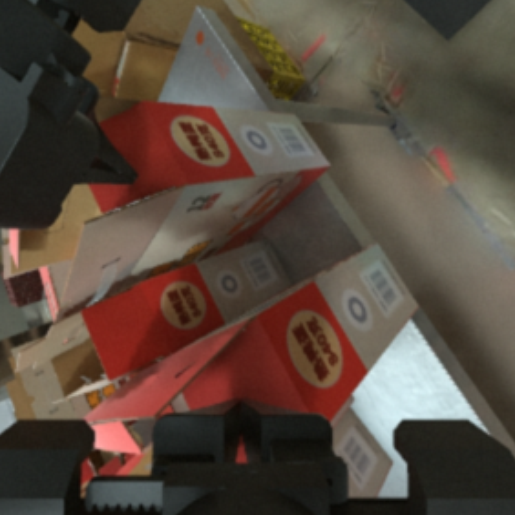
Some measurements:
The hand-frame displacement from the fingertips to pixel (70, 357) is 10.9 inches to the left, 2.9 inches down and 12.2 inches forward.
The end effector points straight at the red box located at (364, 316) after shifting 4.5 inches to the right and 1.5 inches up.
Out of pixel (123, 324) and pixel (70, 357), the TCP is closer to pixel (123, 324).
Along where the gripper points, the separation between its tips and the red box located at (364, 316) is 3.4 inches.
